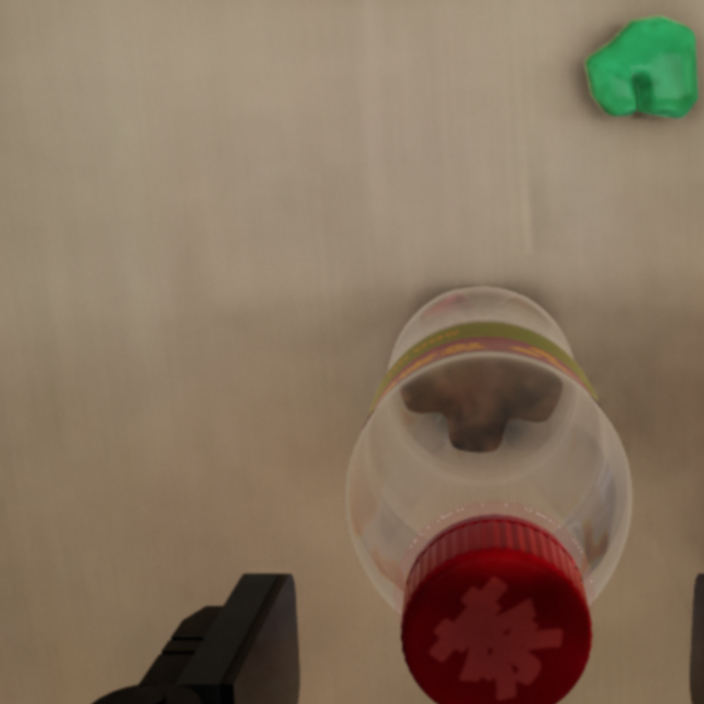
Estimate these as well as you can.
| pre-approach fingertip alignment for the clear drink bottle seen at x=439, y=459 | 0.9 cm to the left, 1.6 cm up |
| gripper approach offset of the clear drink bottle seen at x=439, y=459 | 4.1 cm |
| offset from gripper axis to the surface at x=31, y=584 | 17.8 cm to the left, 9.1 cm down |
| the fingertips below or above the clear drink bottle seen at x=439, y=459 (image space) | below |
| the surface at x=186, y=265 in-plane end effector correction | 10.8 cm to the left, 3.4 cm up |
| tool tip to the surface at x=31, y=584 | 31.0 cm |
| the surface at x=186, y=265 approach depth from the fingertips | 23.7 cm |
